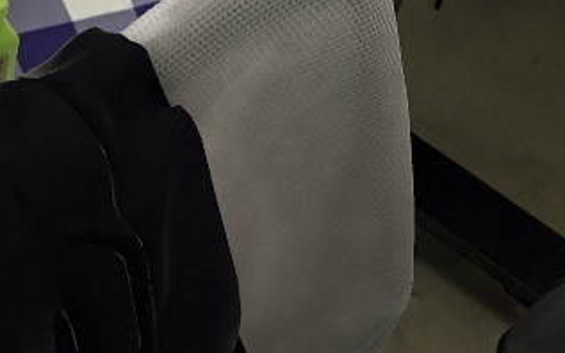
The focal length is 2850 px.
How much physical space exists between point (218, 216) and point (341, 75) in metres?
0.121

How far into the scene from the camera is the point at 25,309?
1393mm

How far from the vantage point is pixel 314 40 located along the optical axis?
155.1 cm

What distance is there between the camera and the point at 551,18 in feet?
9.298

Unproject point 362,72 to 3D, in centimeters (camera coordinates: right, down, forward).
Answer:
(4.5, -5.8, 159.5)

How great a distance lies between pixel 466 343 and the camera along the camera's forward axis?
264.7 cm

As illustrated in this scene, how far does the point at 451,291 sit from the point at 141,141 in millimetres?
1248

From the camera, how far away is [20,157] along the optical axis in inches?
54.76

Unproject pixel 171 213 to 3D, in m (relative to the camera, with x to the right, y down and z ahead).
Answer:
(-0.057, 0.019, 1.478)

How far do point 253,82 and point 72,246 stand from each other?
18.1cm

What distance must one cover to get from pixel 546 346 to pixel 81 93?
1.907 feet

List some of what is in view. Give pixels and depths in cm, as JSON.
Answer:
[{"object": "black clothing", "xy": [118, 202], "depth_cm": 143.8}]

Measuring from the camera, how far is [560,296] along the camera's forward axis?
192.2cm

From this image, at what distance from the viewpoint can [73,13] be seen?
6.140 ft

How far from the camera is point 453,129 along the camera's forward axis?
2754mm
